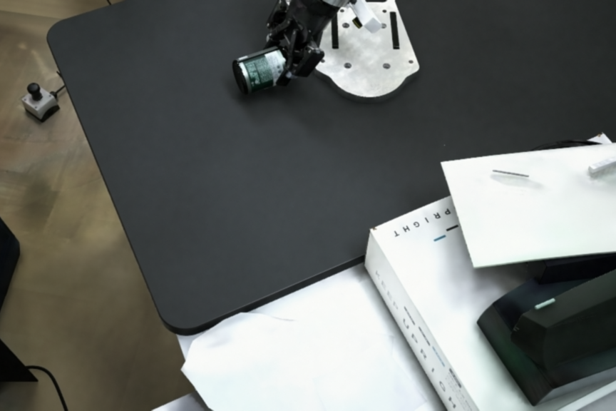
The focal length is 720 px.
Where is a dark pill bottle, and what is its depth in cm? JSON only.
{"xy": [257, 72], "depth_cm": 122.4}
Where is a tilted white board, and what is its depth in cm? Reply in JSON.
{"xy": [531, 224], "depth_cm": 94.2}
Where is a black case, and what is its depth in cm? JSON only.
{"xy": [584, 315], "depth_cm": 83.1}
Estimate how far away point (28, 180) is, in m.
2.070
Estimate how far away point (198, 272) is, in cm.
110.7
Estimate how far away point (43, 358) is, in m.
1.795
